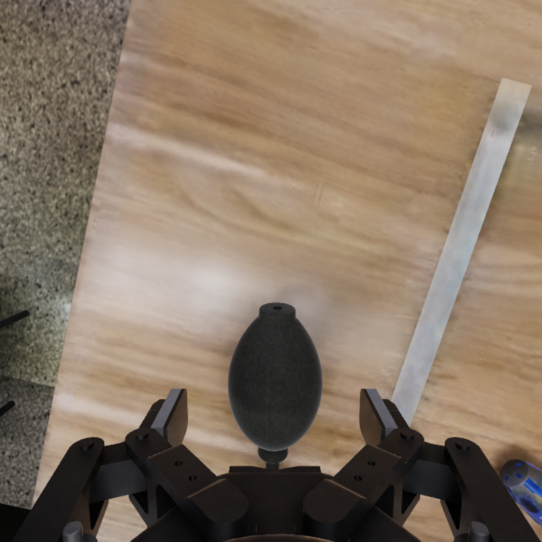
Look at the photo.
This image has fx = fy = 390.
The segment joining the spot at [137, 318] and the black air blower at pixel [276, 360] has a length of 10.0 centimeters.
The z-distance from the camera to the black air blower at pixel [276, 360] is 19.9 centimeters.
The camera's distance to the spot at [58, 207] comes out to 109.2 centimeters.
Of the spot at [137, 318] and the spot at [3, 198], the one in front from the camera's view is the spot at [137, 318].
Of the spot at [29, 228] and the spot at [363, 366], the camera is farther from the spot at [29, 228].
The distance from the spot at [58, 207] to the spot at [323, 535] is 118.5 centimeters.
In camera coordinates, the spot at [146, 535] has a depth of 10.6 centimeters.
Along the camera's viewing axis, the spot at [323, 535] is 10.0 centimeters out.
